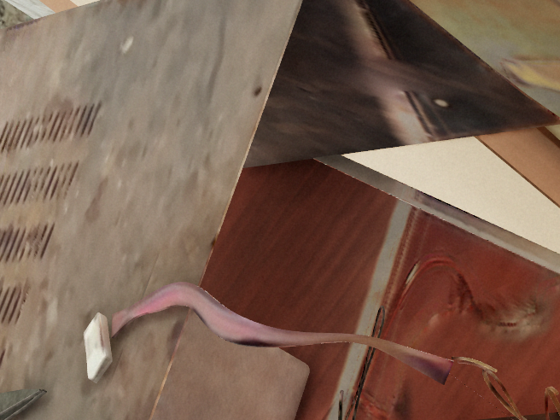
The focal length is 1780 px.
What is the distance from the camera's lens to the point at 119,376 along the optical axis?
0.591m

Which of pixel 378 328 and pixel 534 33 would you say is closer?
pixel 378 328

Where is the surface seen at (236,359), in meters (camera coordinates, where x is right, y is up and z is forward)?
(-0.018, -0.061, 0.727)

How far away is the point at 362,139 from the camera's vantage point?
0.791m

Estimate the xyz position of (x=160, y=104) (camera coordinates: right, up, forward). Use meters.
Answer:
(-0.045, 0.039, 0.668)

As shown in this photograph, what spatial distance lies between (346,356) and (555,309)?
115mm

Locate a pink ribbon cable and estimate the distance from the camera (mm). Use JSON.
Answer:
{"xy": [202, 306], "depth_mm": 571}

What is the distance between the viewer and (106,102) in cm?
70.7

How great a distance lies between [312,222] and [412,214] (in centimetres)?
7.0

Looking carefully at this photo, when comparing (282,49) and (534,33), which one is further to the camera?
(534,33)

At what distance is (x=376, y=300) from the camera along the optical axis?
74.2 centimetres

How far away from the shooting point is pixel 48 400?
62.2 cm

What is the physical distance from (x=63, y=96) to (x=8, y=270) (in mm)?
83

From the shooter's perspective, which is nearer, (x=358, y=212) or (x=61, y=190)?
(x=61, y=190)

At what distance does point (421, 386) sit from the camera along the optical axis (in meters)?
0.693

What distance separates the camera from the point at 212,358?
720 mm

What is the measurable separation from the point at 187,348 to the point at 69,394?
0.351 feet

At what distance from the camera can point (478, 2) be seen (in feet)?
2.614
